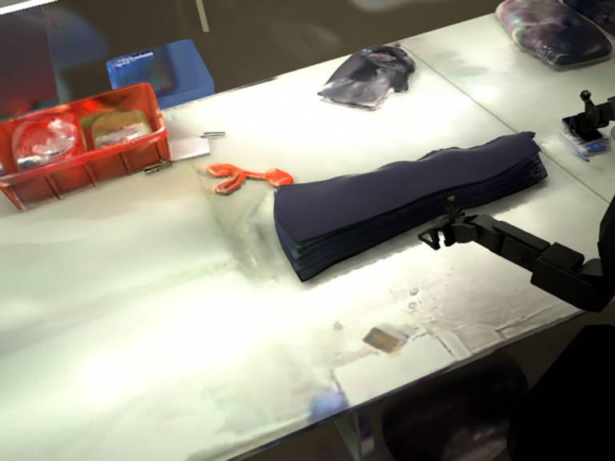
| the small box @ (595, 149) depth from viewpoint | 2.15 m |
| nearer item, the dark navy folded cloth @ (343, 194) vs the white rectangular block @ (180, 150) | the dark navy folded cloth |
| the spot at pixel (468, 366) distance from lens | 2.34 m |
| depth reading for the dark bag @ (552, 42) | 2.64 m |
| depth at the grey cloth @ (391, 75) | 2.69 m |
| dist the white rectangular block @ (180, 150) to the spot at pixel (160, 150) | 0.12 m |
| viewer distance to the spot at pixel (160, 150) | 2.38 m |
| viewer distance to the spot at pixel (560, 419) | 1.99 m |
